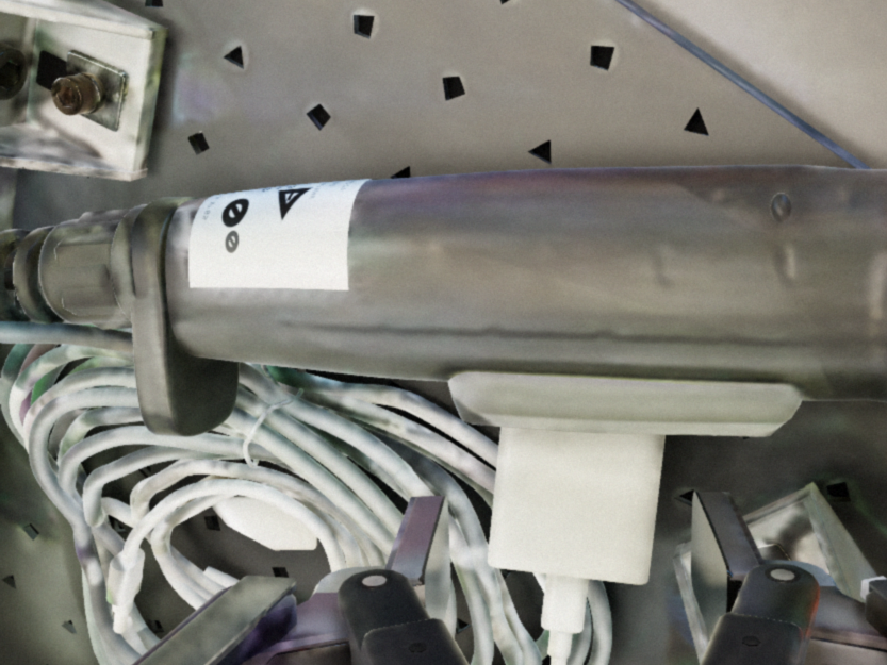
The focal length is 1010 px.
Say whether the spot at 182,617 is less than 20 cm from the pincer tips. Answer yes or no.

Yes.

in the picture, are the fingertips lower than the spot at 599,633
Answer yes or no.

No.

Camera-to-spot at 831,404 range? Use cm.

22.7 cm.

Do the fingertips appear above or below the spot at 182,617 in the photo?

Above.

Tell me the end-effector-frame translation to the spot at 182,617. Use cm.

Left: 11.8 cm, down: 6.7 cm, forward: 8.8 cm.

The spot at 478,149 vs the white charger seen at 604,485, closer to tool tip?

The white charger seen at 604,485.

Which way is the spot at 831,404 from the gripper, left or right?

Right.

